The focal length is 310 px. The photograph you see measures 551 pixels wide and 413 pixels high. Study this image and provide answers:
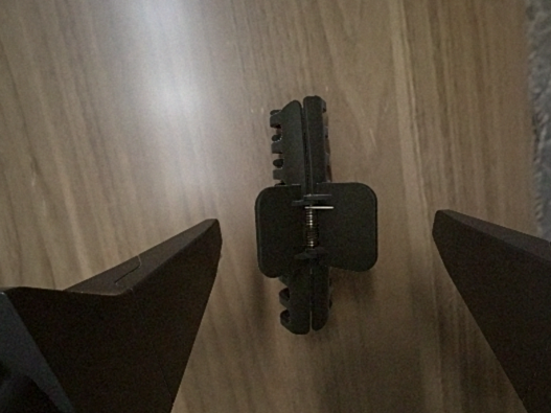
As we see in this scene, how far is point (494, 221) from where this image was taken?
0.169 meters

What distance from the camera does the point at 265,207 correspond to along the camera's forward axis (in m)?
0.108

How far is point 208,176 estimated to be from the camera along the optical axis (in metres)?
0.159

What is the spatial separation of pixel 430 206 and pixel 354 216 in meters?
0.077

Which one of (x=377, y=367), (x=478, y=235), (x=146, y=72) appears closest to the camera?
(x=478, y=235)

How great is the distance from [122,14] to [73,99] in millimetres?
46

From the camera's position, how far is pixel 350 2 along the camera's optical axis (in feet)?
0.508

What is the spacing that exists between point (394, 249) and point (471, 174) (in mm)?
58

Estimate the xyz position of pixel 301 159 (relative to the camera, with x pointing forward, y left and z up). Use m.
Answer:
(0.125, -0.011, 0.019)

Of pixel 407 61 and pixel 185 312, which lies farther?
pixel 407 61

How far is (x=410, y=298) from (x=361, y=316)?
30 mm

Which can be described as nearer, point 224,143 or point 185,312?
point 185,312

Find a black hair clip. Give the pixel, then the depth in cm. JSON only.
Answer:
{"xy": [335, 234], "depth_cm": 12.0}

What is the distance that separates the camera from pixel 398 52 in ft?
0.519

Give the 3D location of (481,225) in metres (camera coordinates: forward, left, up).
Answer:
(0.085, -0.058, -0.005)

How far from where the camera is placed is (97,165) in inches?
6.15

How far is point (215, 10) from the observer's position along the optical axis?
152 millimetres

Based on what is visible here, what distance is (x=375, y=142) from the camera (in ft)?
0.531
